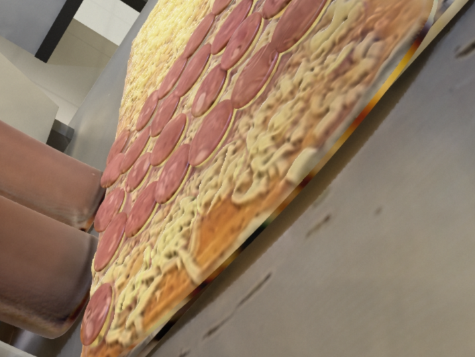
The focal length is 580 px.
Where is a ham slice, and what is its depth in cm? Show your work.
Position in the image: (100, 297)
Opposite edges: (84, 345), (107, 283)
Apparent span = √((107 - 84)² + (345 - 283)²) = 66 px
True span ≈ 3.2 cm
Distance = focal length × true span / apparent span = 580 × 3.2 / 66 = 28.1 cm
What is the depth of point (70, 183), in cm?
45.3
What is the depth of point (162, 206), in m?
0.295
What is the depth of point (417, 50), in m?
0.187
